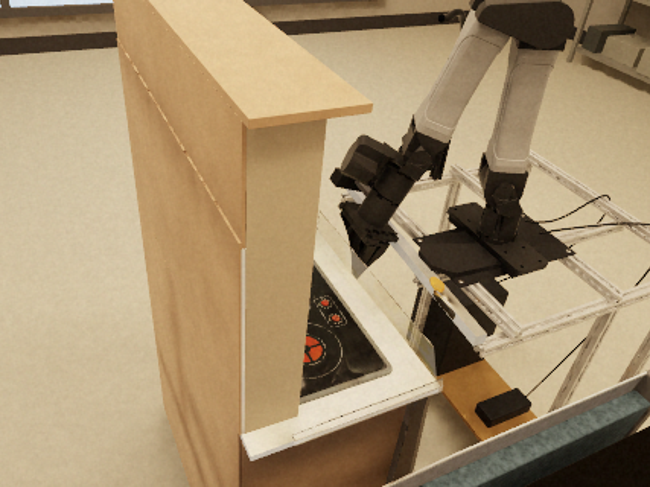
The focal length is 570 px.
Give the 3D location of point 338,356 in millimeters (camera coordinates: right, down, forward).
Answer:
(20, 163, 826)

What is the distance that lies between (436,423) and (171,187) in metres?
1.102

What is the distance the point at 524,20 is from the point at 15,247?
1867 mm

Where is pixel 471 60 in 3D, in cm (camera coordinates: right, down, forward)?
(20.8, -26.1, 82.2)

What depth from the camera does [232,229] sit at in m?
0.551

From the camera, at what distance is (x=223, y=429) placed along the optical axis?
31.72 inches

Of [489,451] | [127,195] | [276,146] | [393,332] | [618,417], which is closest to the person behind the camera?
[276,146]

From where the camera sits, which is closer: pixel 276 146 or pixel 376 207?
pixel 276 146

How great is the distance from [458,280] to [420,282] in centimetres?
6.7

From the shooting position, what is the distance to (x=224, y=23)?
2.079 ft

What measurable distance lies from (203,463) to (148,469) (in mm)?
408

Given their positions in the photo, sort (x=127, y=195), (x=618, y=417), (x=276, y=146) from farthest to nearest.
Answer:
(x=127, y=195) → (x=618, y=417) → (x=276, y=146)

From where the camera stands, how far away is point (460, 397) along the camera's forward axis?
1.541 m

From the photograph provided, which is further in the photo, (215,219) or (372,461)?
(372,461)

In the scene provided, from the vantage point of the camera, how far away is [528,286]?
6.844 ft

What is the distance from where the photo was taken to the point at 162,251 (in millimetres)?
983

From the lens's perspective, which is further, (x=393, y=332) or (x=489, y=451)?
(x=393, y=332)

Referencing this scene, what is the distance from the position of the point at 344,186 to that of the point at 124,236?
133.3 cm

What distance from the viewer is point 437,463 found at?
21.08 inches

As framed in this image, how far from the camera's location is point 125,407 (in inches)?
59.97

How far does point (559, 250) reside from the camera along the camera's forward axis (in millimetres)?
1042

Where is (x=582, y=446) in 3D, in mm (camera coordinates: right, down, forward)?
(283, 223, 637)

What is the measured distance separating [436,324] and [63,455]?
998mm
